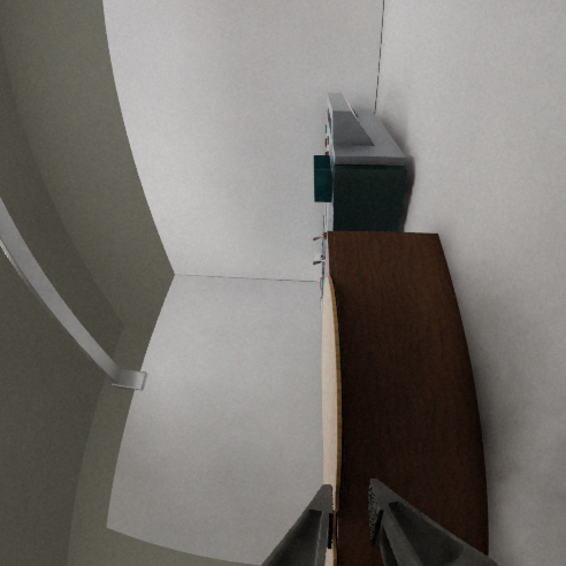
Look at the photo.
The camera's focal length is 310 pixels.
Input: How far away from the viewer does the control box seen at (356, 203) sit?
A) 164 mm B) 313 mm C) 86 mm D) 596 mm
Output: B
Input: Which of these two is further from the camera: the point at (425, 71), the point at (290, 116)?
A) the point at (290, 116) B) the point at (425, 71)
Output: A
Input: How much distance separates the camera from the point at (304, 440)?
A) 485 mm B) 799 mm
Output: A
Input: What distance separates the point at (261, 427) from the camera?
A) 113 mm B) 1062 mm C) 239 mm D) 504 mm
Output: D
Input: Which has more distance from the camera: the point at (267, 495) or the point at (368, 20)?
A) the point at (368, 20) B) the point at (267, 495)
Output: B
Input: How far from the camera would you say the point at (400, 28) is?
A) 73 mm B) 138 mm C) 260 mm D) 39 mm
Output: C
